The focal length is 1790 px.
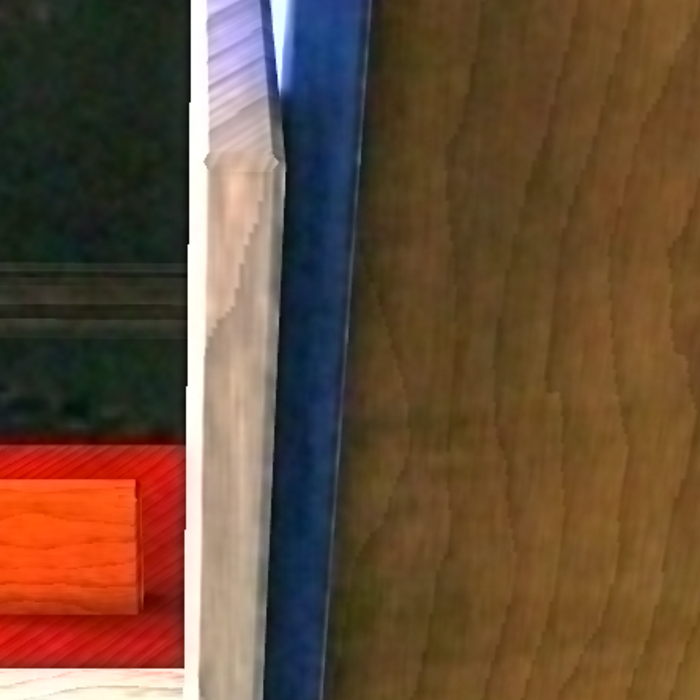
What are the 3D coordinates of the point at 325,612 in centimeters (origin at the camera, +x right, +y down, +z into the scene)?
(-0.2, 2.2, 15.4)

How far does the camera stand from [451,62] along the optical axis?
14.3cm

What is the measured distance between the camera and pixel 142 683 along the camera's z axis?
388mm

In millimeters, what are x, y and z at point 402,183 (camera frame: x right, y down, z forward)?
(4, -14, 149)

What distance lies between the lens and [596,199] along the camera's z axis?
0.495ft

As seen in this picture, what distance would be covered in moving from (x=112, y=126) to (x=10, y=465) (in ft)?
0.506

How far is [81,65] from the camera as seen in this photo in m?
0.577

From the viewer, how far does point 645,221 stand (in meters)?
0.153

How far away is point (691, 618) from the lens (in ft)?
0.589

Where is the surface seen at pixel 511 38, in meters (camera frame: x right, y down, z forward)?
(0.013, -0.024, 0.142)

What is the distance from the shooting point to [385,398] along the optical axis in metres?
0.161

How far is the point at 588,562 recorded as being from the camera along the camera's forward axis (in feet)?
0.572

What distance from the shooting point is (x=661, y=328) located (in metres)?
0.159

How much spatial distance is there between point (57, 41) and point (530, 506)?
1.421ft

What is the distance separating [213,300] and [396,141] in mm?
31
